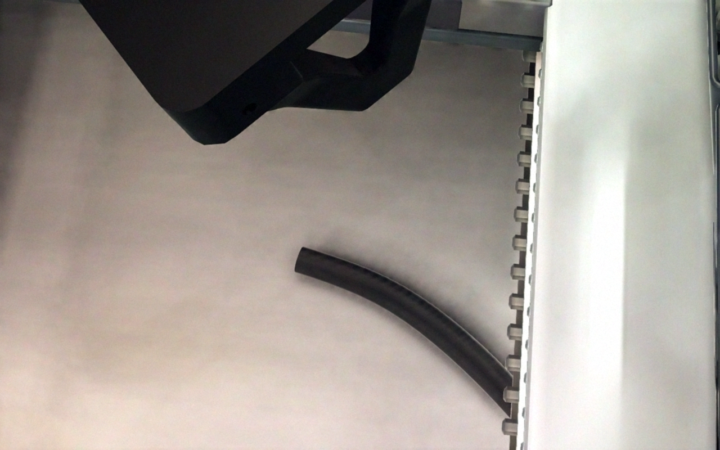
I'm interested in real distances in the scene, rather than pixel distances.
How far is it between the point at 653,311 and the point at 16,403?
20.9cm

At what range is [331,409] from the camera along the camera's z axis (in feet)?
1.85

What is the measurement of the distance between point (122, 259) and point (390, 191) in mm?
91

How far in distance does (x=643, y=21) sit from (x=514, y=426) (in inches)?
4.60

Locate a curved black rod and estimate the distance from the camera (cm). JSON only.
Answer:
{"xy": [332, 275], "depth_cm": 58.2}

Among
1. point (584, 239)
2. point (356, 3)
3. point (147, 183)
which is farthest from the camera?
point (147, 183)

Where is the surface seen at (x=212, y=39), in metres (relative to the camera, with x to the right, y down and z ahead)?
(-0.022, -0.027, 0.273)

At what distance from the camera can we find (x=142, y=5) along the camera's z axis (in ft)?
0.92

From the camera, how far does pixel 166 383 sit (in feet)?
1.86

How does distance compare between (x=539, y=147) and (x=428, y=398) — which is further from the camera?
(x=428, y=398)

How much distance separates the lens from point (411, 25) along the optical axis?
0.35 m

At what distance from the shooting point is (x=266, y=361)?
573mm

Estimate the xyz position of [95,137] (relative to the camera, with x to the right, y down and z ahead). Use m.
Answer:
(-0.088, -0.029, 0.616)

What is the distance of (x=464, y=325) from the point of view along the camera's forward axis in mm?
584

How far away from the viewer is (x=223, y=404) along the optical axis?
564 mm

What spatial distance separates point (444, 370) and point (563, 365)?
13.3 cm

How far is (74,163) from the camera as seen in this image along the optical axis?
610mm

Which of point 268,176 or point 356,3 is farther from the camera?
point 268,176
